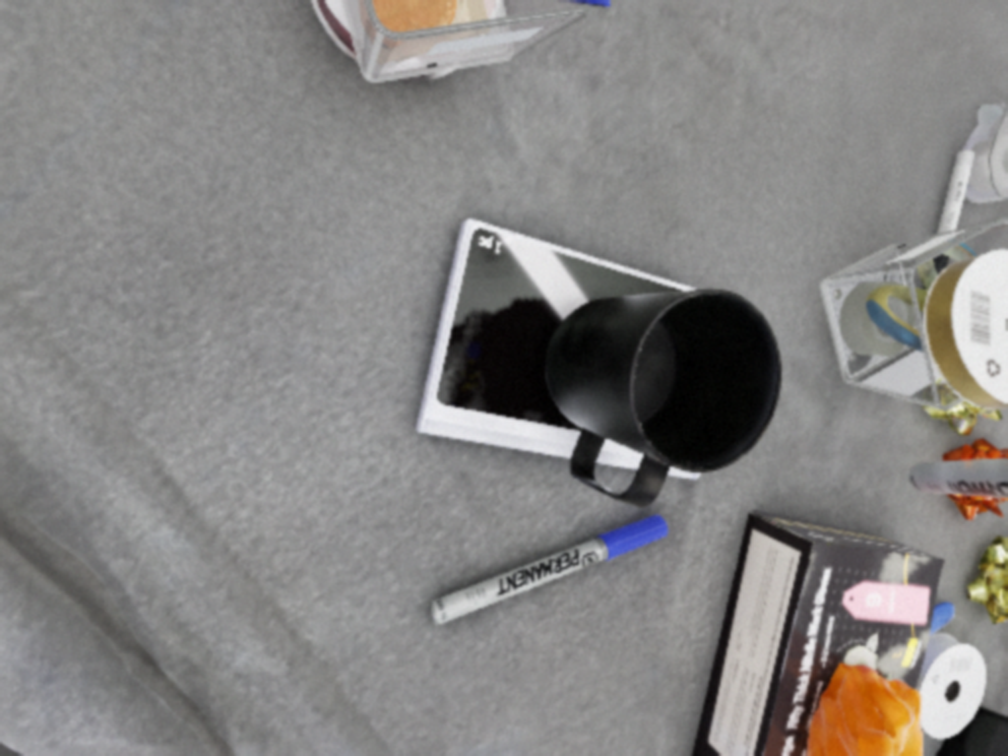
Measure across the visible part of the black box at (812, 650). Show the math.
Physical size ≈ 14.4 cm
Edges: (720, 629), (919, 676)
Size in the image = √((919 − 720)² + (676 − 629)²) = 204 px
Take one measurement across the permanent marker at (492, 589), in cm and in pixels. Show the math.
Physical size ≈ 11.7 cm
Edges: (431, 614), (606, 545)
Size in the image = √((606 − 431)² + (614 − 545)²) = 188 px
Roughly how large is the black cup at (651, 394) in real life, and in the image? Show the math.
Physical size ≈ 11.1 cm
Edges: (567, 417), (781, 360)
Size in the image = √((781 − 567)² + (417 − 360)²) = 221 px
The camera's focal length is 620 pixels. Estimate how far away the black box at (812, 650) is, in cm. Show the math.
Distance = focal length × physical size / size in the image = 620 × 14.4 / 204 = 43.8 cm
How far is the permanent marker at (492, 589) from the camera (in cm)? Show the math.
Distance = focal length × physical size / size in the image = 620 × 11.7 / 188 = 38.6 cm
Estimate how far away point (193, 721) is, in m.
0.32
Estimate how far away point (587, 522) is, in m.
0.41
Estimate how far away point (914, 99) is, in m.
0.47
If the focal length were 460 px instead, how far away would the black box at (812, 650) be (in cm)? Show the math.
Distance = focal length × physical size / size in the image = 460 × 14.4 / 204 = 32.5 cm
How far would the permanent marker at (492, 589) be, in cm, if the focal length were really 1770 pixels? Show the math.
Distance = focal length × physical size / size in the image = 1770 × 11.7 / 188 = 110.2 cm
